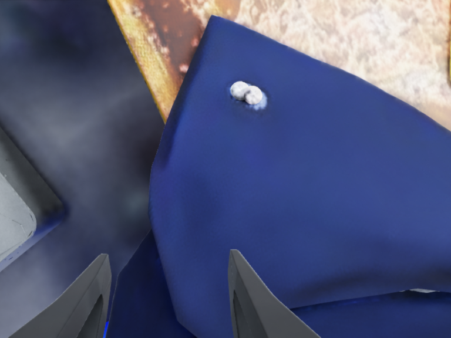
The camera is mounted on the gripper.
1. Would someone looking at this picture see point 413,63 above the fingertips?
Yes.
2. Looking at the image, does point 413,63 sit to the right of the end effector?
Yes.
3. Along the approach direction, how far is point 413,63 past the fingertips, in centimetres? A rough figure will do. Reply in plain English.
The remaining forward travel before the fingers are even with point 413,63 is 19 cm.
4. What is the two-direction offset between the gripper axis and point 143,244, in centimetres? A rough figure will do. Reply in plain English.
The in-plane displacement from the gripper axis to point 143,244 amounts to 4 cm left and 14 cm down.
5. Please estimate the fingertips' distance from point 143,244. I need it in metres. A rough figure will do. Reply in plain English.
Right now, point 143,244 is 0.22 m from the gripper tips.
